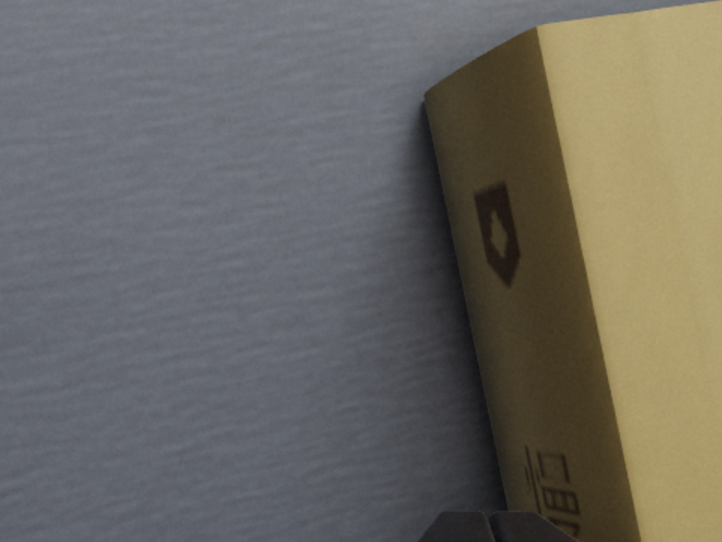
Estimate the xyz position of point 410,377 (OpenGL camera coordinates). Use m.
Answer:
(0.006, -0.012, -0.140)

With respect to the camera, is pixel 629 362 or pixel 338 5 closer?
pixel 629 362

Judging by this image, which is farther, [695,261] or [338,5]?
[338,5]

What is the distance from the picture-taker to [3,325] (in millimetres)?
127

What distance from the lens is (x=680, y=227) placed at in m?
0.12

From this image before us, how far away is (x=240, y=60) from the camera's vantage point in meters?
0.14

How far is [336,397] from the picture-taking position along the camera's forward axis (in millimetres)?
137

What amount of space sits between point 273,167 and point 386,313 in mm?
21

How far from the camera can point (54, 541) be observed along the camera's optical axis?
0.13 m

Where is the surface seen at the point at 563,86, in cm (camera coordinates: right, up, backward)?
(1.9, 1.7, -11.4)

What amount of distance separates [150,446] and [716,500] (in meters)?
0.06

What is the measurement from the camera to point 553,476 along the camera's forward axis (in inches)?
4.94

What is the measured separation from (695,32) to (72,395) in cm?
7.3

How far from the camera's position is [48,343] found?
0.13 meters

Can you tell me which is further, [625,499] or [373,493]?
[373,493]

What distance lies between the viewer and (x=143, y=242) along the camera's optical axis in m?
0.13

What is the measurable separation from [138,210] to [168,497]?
0.03 m

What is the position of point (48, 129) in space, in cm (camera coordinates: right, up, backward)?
(-3.3, 1.5, -13.0)

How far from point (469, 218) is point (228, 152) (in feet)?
0.09

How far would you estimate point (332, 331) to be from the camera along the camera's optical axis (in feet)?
0.45
